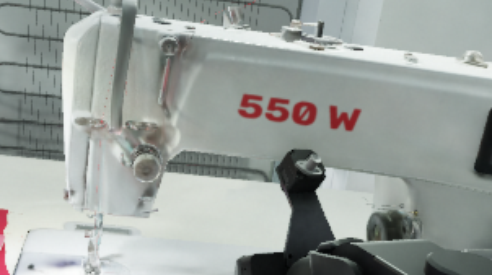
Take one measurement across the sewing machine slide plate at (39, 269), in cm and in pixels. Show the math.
Physical size ~ 5.4 cm
Opposite edges: (16, 266), (79, 272)
Apparent size = sqrt((79 - 16)**2 + (272 - 266)**2) = 63 px
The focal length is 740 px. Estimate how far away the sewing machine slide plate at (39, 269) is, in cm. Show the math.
Depth = focal length * physical size / apparent size = 740 * 5.4 / 63 = 63.4 cm
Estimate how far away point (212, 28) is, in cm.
60.1
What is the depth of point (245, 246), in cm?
75.5
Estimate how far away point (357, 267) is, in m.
0.434
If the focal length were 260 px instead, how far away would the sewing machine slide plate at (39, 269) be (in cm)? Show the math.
Depth = focal length * physical size / apparent size = 260 * 5.4 / 63 = 22.3 cm
